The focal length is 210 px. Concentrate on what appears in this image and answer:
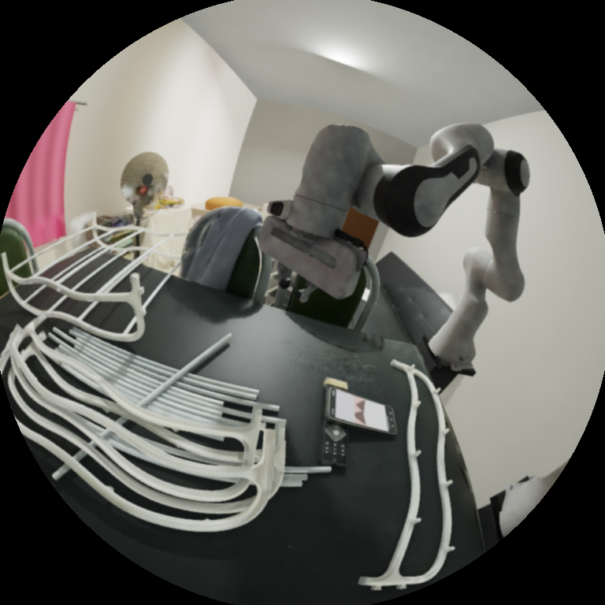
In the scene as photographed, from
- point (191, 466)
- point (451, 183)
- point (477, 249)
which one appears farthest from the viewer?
point (477, 249)

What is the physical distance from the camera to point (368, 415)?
0.346 metres

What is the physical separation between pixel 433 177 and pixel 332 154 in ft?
0.441

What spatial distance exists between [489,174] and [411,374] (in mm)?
553

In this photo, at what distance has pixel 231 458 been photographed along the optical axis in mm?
209

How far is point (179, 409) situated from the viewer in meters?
0.262

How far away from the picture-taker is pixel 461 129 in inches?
9.19

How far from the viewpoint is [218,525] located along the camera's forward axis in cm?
12.4

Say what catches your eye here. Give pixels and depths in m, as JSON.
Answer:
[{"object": "smartphone", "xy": [370, 418], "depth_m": 0.341}, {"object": "black tv remote", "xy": [336, 444], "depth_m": 0.284}, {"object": "pole", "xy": [162, 387], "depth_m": 0.270}]

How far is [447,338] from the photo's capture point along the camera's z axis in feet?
1.915

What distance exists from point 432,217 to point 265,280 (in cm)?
48.5

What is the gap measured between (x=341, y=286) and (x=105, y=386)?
380 millimetres

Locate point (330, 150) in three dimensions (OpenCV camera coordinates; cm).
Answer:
(3.7, -20.1, 23.3)

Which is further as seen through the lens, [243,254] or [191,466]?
[243,254]

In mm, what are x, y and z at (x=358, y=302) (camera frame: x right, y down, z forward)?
(186, -1, 688)

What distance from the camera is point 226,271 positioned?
60.9 cm

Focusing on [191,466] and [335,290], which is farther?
[335,290]

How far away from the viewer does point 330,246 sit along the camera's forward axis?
0.294 metres
